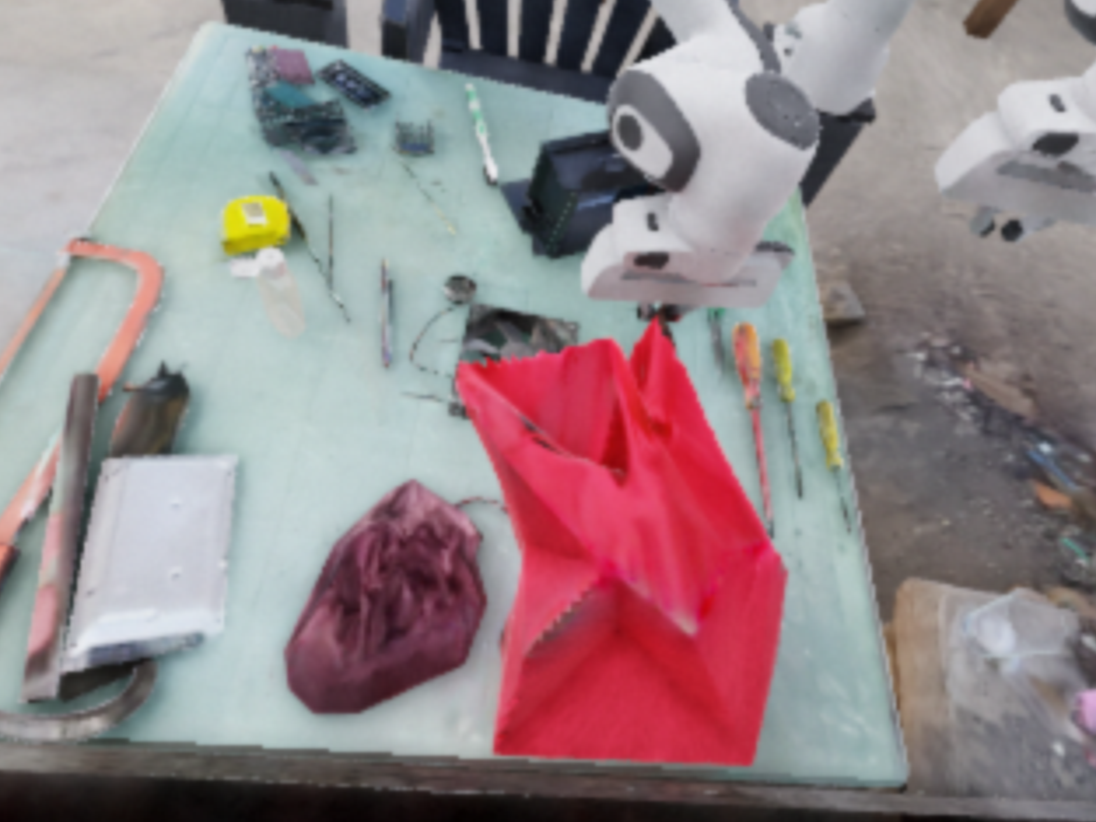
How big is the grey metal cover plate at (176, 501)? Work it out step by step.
Physical size ≈ 15.8 cm
Edge pixels: (142, 657), (156, 458)
Apparent size = √((156 − 142)² + (657 − 458)²) = 199 px
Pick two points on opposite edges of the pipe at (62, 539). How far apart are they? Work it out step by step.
Physical size ≈ 26.2 cm
Edge pixels: (36, 702), (89, 375)
Apparent size = √((89 − 36)² + (702 − 375)²) = 331 px
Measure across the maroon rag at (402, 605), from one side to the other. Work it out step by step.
Physical size ≈ 14.0 cm
Edge pixels: (322, 571), (474, 636)
Apparent size = √((474 − 322)² + (636 − 571)²) = 165 px
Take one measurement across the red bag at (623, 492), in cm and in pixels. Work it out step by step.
Physical size ≈ 27.9 cm
Edge pixels: (607, 339), (651, 761)
Apparent size = √((651 − 607)² + (761 − 339)²) = 424 px
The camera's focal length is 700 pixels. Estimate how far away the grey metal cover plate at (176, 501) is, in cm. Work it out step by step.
Depth = focal length × physical size ÷ apparent size = 700 × 15.8 ÷ 199 = 55.6 cm
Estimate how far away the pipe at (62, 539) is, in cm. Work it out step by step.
Depth = focal length × physical size ÷ apparent size = 700 × 26.2 ÷ 331 = 55.4 cm
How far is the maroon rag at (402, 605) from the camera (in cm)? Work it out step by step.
Depth = focal length × physical size ÷ apparent size = 700 × 14.0 ÷ 165 = 59.4 cm
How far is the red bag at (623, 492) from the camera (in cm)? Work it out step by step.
Depth = focal length × physical size ÷ apparent size = 700 × 27.9 ÷ 424 = 46.1 cm
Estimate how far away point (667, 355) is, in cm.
54.7
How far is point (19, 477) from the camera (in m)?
0.595
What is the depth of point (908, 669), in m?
1.218
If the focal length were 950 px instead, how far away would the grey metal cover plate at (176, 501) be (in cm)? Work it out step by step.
Depth = focal length × physical size ÷ apparent size = 950 × 15.8 ÷ 199 = 75.4 cm
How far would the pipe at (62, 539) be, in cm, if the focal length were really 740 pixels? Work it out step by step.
Depth = focal length × physical size ÷ apparent size = 740 × 26.2 ÷ 331 = 58.6 cm
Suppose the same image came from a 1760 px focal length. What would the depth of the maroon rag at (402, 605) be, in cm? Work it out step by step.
Depth = focal length × physical size ÷ apparent size = 1760 × 14.0 ÷ 165 = 149.3 cm
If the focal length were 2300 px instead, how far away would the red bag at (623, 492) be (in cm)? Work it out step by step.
Depth = focal length × physical size ÷ apparent size = 2300 × 27.9 ÷ 424 = 151.3 cm
